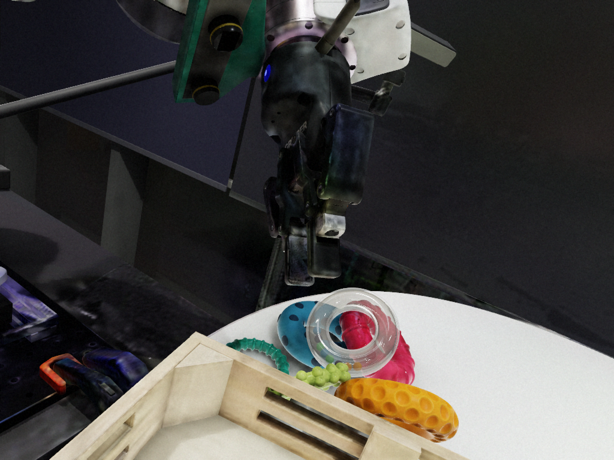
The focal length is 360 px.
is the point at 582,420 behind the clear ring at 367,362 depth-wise yes
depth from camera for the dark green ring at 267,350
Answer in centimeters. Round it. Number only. 33
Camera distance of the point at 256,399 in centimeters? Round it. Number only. 25
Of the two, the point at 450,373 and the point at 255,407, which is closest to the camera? point at 255,407
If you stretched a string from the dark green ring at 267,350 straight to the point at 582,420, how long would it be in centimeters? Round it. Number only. 36
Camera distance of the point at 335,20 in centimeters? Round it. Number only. 25
